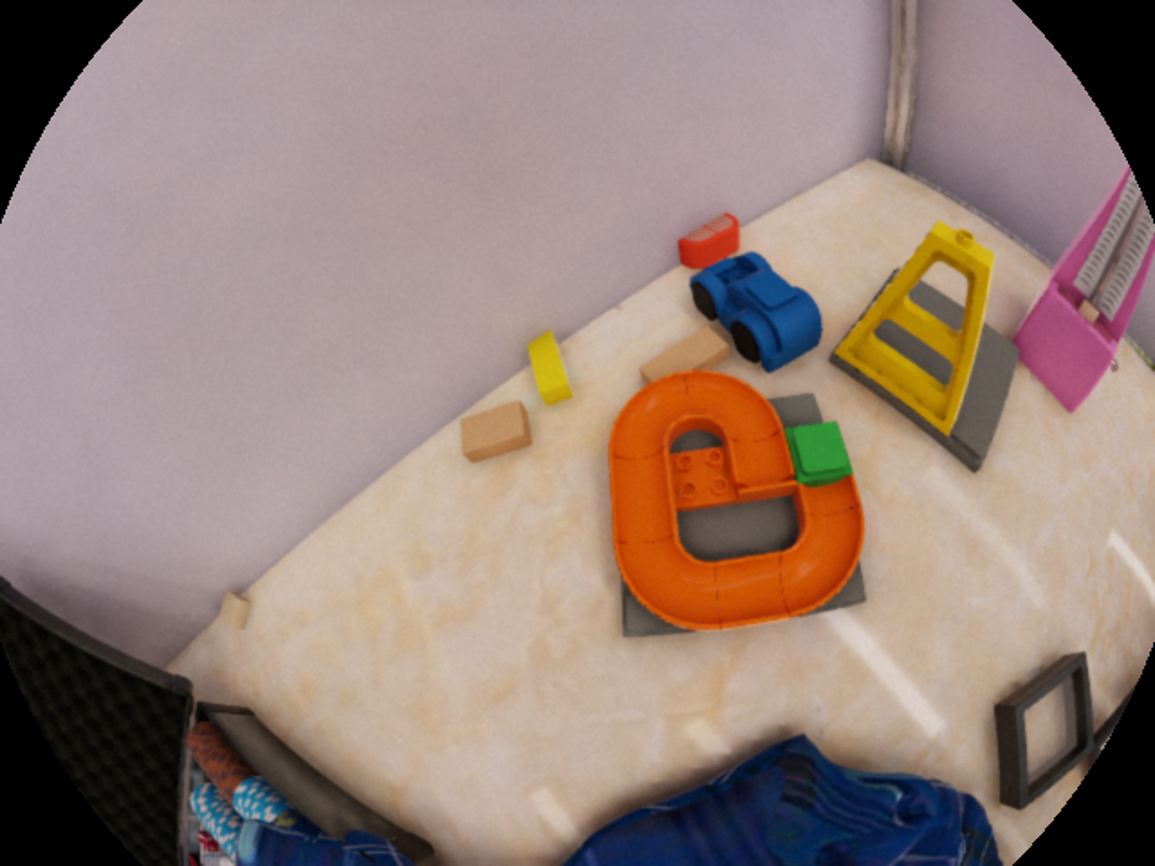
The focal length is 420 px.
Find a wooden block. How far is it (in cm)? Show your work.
Pixel: (497, 435)
Opposite edges: (462, 443), (528, 421)
Size in the image = √((528 − 462)² + (443 − 421)²) = 70 px
Real size ≈ 4.7 cm
Distance = focal length × real size ÷ size in the image = 420 × 4.7 ÷ 70 = 28.2 cm
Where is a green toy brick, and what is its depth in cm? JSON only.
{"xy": [831, 460], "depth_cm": 18.6}
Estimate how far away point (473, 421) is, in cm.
28.1
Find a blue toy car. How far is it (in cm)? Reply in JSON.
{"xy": [789, 323], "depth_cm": 23.3}
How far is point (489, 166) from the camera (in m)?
0.195
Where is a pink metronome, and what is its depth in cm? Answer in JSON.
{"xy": [1036, 340], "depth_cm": 17.6}
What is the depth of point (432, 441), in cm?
30.5
